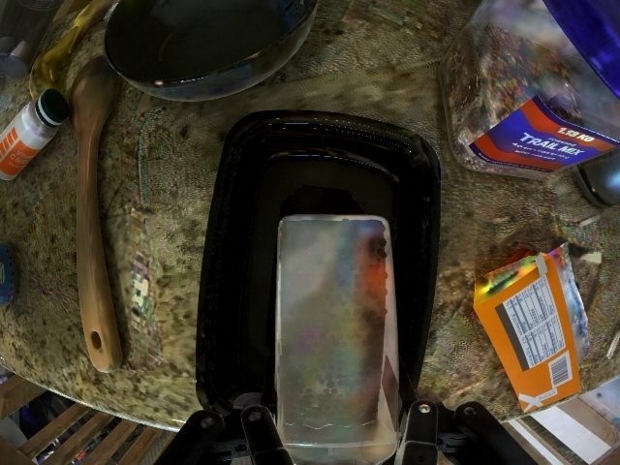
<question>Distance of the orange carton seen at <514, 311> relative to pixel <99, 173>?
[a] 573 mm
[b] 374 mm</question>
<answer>[b] 374 mm</answer>
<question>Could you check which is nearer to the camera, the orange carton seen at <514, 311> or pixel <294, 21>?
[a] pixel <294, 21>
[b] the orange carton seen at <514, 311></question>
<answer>[b] the orange carton seen at <514, 311></answer>
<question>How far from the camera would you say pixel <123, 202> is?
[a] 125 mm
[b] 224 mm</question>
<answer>[b] 224 mm</answer>
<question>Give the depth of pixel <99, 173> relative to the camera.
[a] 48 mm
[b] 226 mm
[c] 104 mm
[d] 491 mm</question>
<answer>[b] 226 mm</answer>
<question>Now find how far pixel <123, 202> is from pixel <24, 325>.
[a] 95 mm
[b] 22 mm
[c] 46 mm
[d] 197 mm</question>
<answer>[d] 197 mm</answer>
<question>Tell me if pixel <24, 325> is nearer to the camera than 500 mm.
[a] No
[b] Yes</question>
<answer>[b] Yes</answer>
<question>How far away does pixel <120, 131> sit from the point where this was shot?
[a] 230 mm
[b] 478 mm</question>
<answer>[a] 230 mm</answer>
